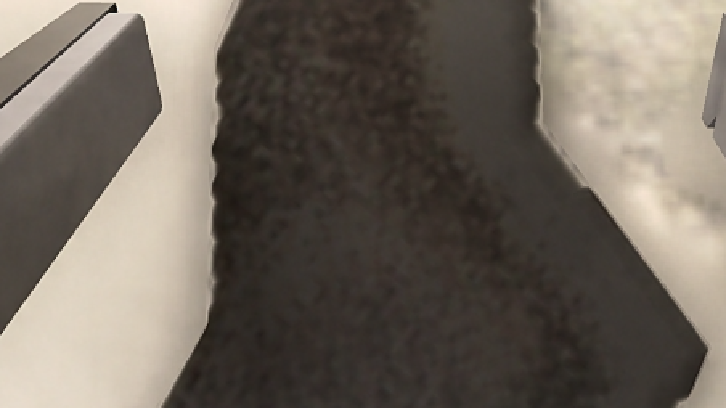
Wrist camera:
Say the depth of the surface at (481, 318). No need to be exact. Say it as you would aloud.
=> nine centimetres
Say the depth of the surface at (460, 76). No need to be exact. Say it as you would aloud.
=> nine centimetres
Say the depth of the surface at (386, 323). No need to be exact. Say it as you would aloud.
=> nine centimetres
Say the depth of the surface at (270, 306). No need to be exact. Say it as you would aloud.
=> nine centimetres
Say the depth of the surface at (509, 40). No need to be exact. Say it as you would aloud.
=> nine centimetres
